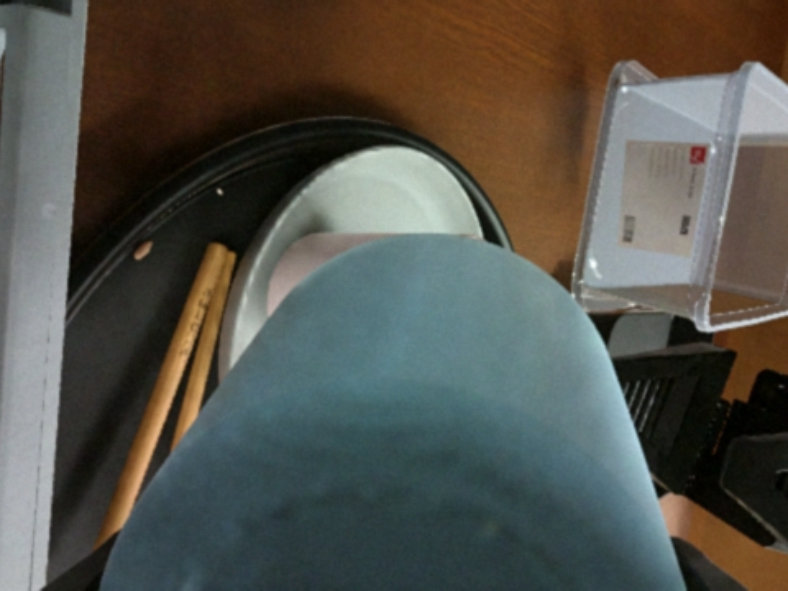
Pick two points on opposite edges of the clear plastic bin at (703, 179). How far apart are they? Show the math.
Actual size ≈ 16.7 cm
Edges: (687, 318), (732, 72)
Size in pixels = sqrt((732 - 687)^2 + (318 - 72)^2) = 250 px
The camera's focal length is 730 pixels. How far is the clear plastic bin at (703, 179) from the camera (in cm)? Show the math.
Depth = focal length * actual size / size in pixels = 730 * 16.7 / 250 = 48.8 cm
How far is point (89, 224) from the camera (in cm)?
26.0
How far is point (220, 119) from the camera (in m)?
0.295
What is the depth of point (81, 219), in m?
0.258
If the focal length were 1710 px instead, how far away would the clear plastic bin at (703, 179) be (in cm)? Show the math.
Depth = focal length * actual size / size in pixels = 1710 * 16.7 / 250 = 114.2 cm
